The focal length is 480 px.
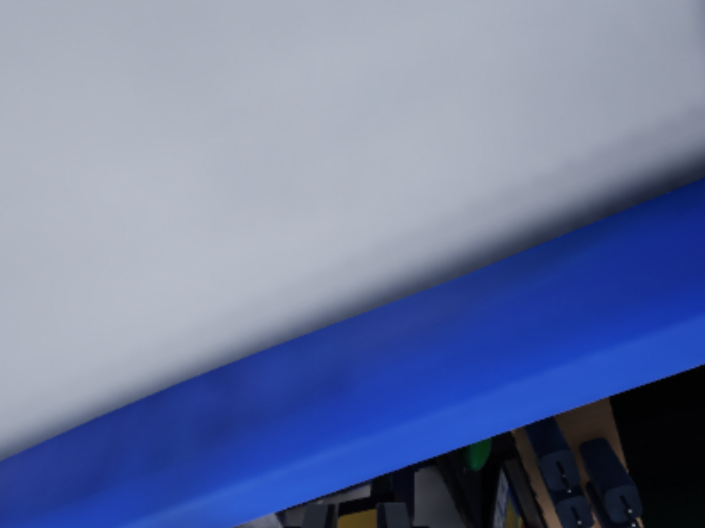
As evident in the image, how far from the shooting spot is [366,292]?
0.232 metres

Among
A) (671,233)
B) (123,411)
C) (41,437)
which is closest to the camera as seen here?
(671,233)

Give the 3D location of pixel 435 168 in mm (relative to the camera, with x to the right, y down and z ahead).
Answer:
(36, -41, 206)

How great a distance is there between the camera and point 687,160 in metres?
0.197

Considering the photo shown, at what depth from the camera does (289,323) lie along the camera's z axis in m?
0.241

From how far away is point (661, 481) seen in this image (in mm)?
1361

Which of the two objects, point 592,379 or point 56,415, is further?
point 56,415

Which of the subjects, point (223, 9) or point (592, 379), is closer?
point (592, 379)

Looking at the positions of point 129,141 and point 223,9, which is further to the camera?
point 129,141

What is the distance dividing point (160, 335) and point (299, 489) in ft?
0.384

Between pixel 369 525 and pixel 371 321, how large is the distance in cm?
10.1

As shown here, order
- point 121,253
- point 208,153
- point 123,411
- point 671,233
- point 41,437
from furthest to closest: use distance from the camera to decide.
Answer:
point 41,437
point 123,411
point 121,253
point 208,153
point 671,233

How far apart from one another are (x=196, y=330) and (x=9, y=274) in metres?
0.093

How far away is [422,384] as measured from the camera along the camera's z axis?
0.566ft

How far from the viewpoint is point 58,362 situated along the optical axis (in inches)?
10.23

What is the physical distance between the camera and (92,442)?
0.252 metres

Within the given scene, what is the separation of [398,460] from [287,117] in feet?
0.460

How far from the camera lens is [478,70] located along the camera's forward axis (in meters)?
0.189

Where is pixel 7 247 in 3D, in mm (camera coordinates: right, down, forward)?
(-164, -8, 234)

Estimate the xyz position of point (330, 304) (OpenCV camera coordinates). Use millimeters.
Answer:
(-11, 20, 236)

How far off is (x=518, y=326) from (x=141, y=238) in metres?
0.171

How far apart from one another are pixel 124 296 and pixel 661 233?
0.240m

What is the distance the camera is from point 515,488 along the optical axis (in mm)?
399
